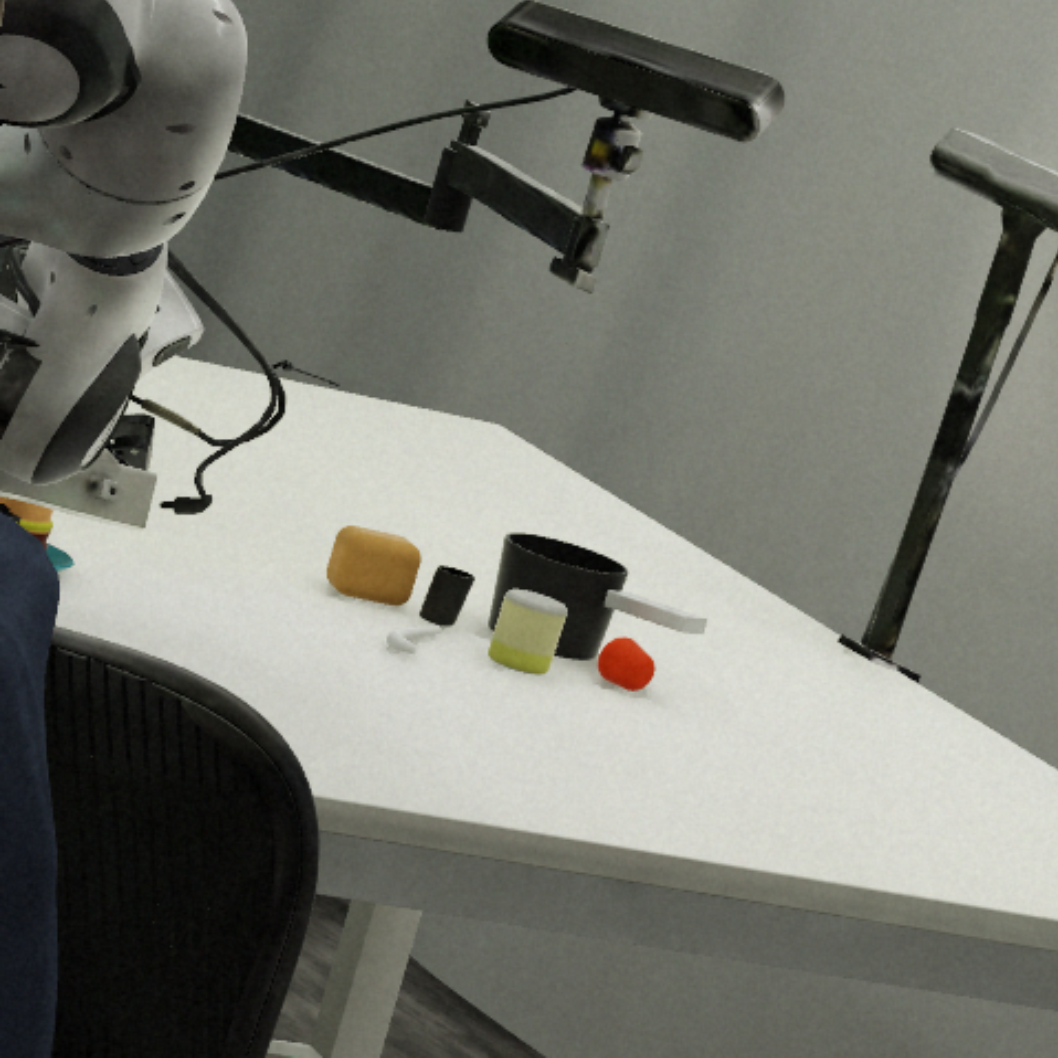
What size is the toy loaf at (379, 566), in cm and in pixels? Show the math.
Real size ≈ 6.4 cm
Edges: (331, 556), (417, 575)
Apparent size = √((417 - 331)² + (575 - 556)²) = 88 px
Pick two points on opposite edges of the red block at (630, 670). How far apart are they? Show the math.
Real size ≈ 4.2 cm
Edges: (605, 645), (646, 686)
Apparent size = √((646 - 605)² + (686 - 645)²) = 58 px
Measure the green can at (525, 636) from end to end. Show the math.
Real size ≈ 5.7 cm
Edges: (515, 671), (539, 594)
Apparent size = √((539 - 515)² + (671 - 594)²) = 81 px
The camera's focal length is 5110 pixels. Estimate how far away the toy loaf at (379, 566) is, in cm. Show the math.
Depth = focal length · real size / apparent size = 5110 · 6.4 / 88 = 371.6 cm
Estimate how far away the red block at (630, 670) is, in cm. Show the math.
Depth = focal length · real size / apparent size = 5110 · 4.2 / 58 = 370.0 cm
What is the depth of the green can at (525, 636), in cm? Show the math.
Depth = focal length · real size / apparent size = 5110 · 5.7 / 81 = 359.6 cm
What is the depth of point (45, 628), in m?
2.48
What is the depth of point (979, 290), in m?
5.22
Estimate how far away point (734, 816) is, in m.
3.35
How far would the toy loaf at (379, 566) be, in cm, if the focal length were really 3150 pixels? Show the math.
Depth = focal length · real size / apparent size = 3150 · 6.4 / 88 = 229.1 cm
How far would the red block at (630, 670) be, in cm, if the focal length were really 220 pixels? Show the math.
Depth = focal length · real size / apparent size = 220 · 4.2 / 58 = 15.9 cm
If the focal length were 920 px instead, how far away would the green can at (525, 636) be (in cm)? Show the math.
Depth = focal length · real size / apparent size = 920 · 5.7 / 81 = 64.7 cm
